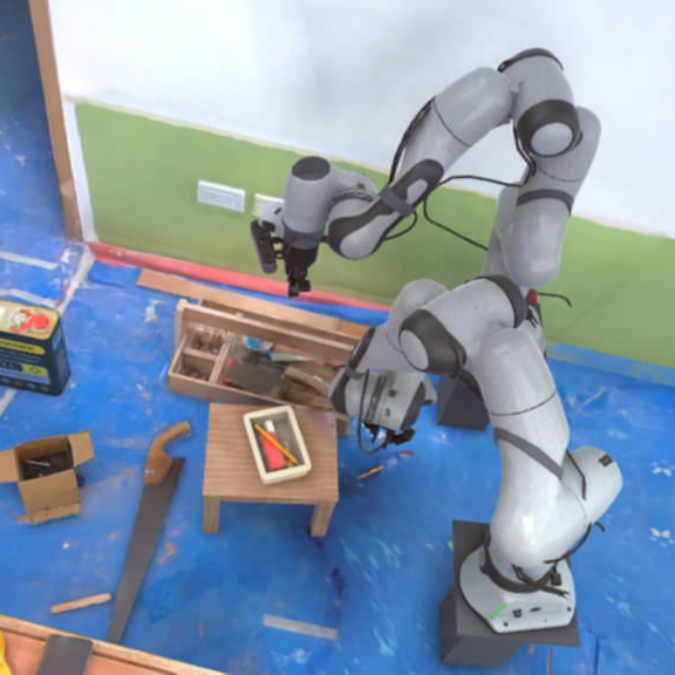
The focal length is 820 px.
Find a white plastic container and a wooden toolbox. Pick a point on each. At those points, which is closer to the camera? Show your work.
White plastic container: pixel (297, 447), depth ≈ 182.1 cm
Wooden toolbox: pixel (274, 332), depth ≈ 204.8 cm
Comparison: 182.1 < 204.8
Closer to the camera: white plastic container
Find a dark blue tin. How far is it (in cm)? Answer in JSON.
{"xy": [1, 327], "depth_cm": 186.7}
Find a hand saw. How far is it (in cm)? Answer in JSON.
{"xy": [145, 524], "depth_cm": 187.8}
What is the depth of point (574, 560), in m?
2.02
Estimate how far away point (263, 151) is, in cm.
201.9
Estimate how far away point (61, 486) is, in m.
1.83
